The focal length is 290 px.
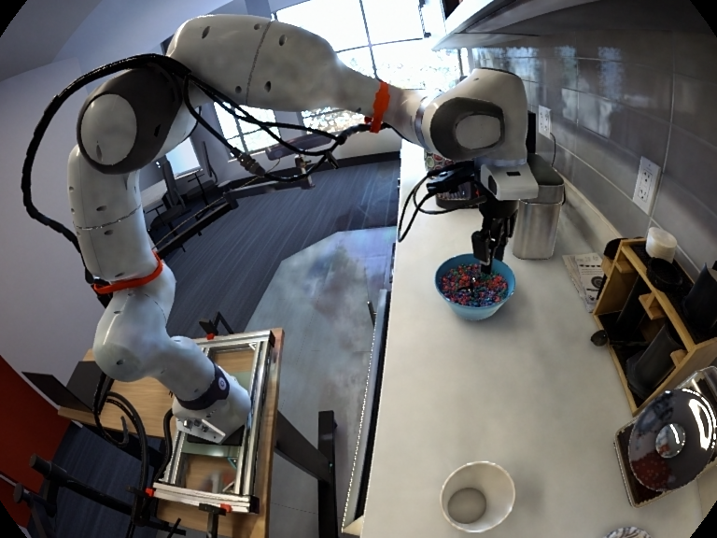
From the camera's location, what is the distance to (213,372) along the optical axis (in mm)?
521

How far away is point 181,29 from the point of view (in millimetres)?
190

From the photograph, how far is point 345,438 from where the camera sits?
1.232 metres

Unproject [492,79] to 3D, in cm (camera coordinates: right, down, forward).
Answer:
(17.4, -24.6, 30.0)

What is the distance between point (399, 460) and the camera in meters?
0.391

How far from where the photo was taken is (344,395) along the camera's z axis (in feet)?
4.677

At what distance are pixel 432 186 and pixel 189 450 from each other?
0.778m

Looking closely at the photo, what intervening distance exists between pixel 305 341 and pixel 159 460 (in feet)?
3.766

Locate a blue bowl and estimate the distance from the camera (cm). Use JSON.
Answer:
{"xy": [502, 270], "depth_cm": 60.4}

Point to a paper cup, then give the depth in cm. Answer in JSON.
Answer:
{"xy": [480, 485], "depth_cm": 30.6}

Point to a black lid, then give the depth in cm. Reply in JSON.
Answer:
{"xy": [653, 261], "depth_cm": 31.3}

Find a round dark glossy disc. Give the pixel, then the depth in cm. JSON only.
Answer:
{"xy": [652, 422], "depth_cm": 19.5}

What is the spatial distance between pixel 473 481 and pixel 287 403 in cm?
132.8

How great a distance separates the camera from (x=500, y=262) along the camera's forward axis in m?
0.609

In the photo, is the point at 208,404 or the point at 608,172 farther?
the point at 608,172

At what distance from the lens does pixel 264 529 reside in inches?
16.06

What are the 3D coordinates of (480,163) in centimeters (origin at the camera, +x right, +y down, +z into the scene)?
(18.3, -15.8, 39.6)

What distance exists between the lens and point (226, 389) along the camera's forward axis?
0.540 m

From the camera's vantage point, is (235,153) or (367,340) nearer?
(235,153)

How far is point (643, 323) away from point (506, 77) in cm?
56.6

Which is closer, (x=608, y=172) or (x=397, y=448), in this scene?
(x=397, y=448)
